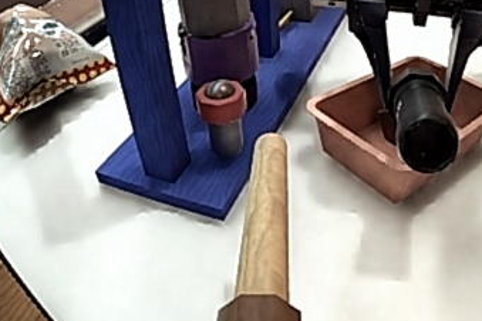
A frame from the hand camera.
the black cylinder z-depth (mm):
254
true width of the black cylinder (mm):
28
